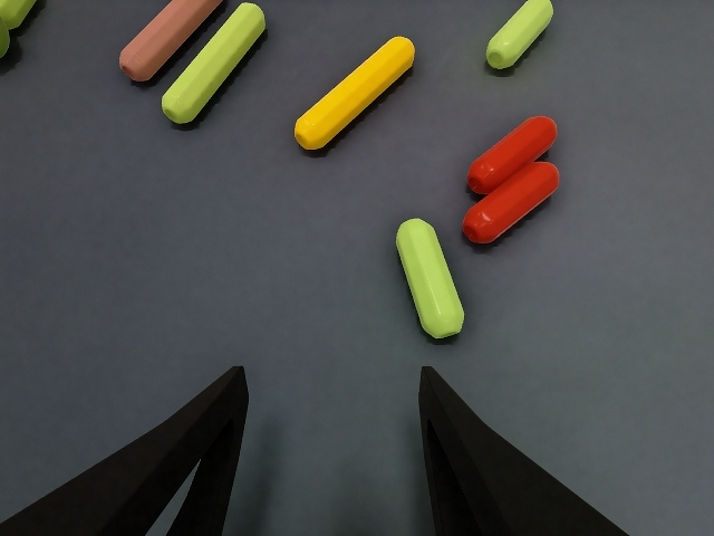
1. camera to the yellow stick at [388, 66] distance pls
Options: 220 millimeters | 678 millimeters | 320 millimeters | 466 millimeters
220 millimeters
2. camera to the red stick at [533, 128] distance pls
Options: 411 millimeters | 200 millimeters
200 millimeters
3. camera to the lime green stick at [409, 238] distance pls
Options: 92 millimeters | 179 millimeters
179 millimeters
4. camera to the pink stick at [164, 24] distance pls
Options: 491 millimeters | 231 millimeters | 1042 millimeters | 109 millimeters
231 millimeters
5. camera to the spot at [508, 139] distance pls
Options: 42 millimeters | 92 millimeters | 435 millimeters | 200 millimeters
200 millimeters
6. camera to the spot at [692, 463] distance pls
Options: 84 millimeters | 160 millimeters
160 millimeters
